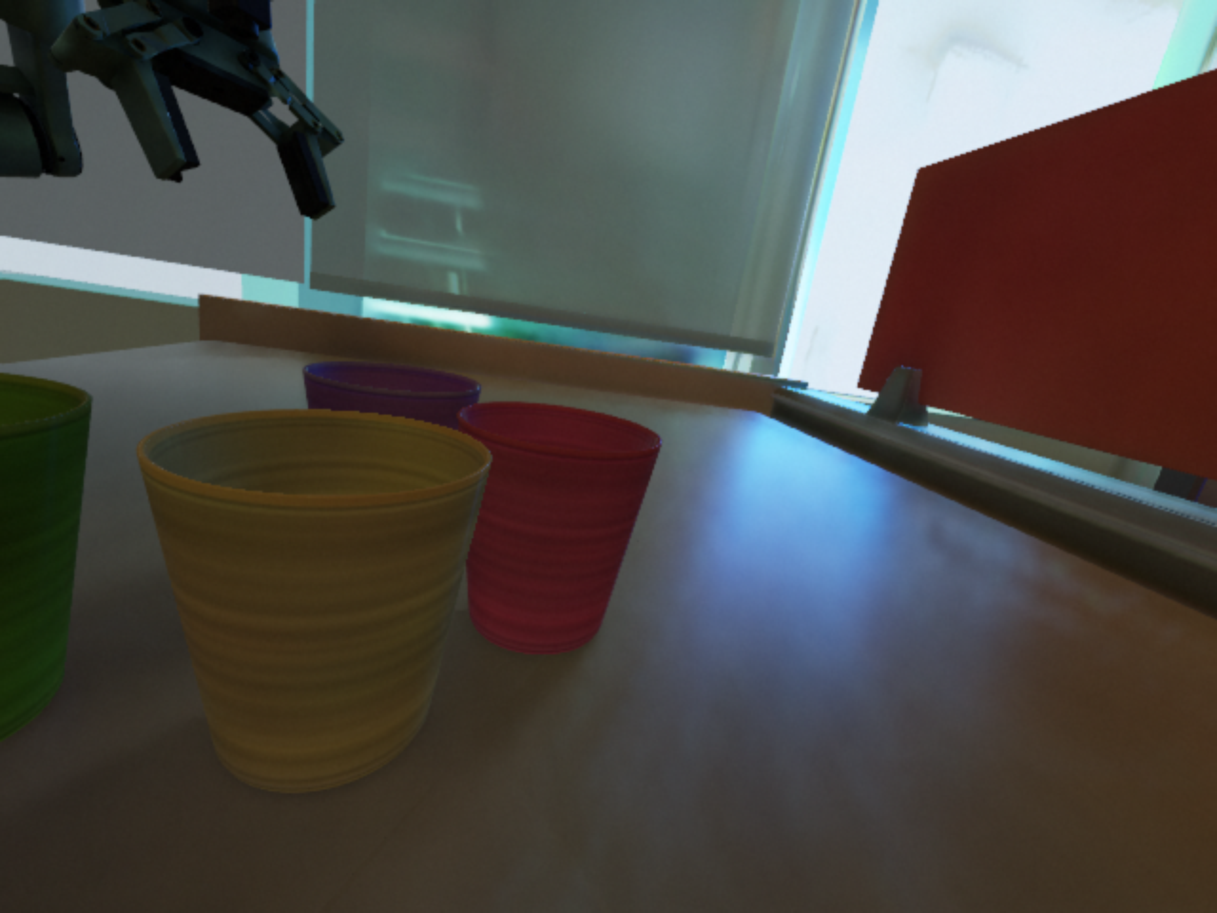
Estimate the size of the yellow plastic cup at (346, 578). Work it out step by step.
Physical span ≈ 10.3 cm
Edge pixels: (302, 409), (393, 756)
Span in pixels = √((393 − 302)² + (756 − 409)²) = 359 px
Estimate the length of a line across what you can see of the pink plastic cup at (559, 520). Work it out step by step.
Physical span ≈ 10.4 cm
Edge pixels: (559, 405), (559, 652)
Span in pixels = 652 − 405 = 247 px
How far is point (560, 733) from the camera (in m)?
0.16
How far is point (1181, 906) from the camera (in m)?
0.14
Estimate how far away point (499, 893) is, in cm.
11.7
